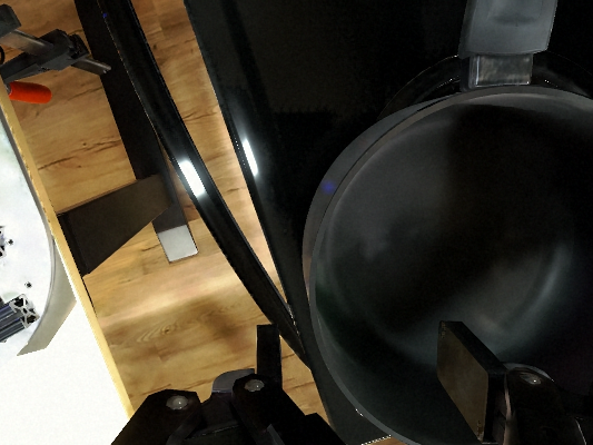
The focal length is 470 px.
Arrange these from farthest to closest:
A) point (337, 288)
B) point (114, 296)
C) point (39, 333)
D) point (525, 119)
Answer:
point (114, 296) → point (39, 333) → point (337, 288) → point (525, 119)

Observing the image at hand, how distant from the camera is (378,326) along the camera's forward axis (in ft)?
1.041

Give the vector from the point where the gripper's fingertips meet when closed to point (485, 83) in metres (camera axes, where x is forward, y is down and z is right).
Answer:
(0.054, -0.107, 0.067)

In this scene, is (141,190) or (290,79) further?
(141,190)

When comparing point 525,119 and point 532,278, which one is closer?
point 525,119

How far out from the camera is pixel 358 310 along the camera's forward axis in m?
0.314

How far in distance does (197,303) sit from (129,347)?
226 mm

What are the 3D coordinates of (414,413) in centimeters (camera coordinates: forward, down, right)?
(27.0, 10.8, 6.7)

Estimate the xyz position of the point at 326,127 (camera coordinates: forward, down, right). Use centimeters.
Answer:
(30.2, -6.1, 1.9)

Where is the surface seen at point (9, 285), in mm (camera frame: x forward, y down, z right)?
(400, 54, -247)

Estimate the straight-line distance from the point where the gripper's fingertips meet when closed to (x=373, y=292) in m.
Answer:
0.147

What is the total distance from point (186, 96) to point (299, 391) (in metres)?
0.848

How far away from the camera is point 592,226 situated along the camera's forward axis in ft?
0.968

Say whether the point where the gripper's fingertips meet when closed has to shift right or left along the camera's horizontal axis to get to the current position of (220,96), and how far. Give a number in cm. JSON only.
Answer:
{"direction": "left", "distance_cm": 6.7}

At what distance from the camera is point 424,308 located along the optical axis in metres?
0.317

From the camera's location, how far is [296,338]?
0.393 meters

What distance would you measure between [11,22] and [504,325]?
0.415 meters

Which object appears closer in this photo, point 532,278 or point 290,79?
point 290,79

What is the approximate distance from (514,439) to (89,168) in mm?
1231

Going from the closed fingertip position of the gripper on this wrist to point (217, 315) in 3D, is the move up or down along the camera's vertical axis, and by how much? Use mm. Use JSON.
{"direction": "down", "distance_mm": 207}

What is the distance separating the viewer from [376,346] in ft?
1.038

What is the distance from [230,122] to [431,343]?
0.196 metres

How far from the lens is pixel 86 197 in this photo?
1.190m

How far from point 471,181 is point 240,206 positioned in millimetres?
949

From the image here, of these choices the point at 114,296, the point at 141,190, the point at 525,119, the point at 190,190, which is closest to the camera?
the point at 525,119

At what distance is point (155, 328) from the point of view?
1.267m

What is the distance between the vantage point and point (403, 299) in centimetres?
31.5
